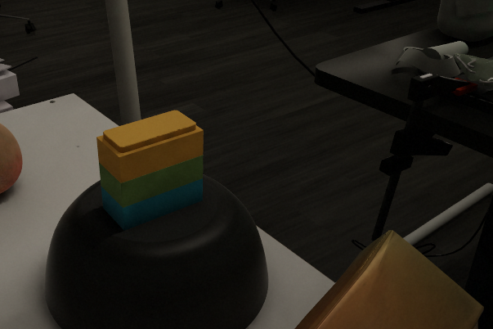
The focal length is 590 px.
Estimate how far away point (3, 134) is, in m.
0.531
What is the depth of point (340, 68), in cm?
78.8
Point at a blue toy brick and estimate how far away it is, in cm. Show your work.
Position in the image: (151, 207)
Edges: (103, 209), (199, 201)
Span in pixels = √((199 - 103)² + (209 - 201)²) = 96 px
Physical span ≈ 6.8 cm
Distance from the camera = focal length · physical span / span in pixels = 590 · 6.8 / 96 = 41.8 cm
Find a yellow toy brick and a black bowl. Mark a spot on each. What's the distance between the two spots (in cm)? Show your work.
Yellow toy brick: at (161, 146), depth ≈ 38.0 cm
Black bowl: at (202, 301), depth ≈ 37.7 cm
Gap in the image plane ≈ 10.3 cm
Depth gap = 38.0 - 37.7 = 0.3 cm
Straight-line distance = √(gap in the image plane² + depth gap²) = √(10.3² + 0.3²) = 10.3 cm
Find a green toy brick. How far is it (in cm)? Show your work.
Position in the image: (170, 178)
Edges: (101, 186), (201, 178)
Span in pixels = √((201 - 101)² + (186 - 178)²) = 100 px
Physical span ≈ 7.0 cm
Distance from the camera = focal length · physical span / span in pixels = 590 · 7.0 / 100 = 41.3 cm
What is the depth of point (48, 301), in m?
0.421
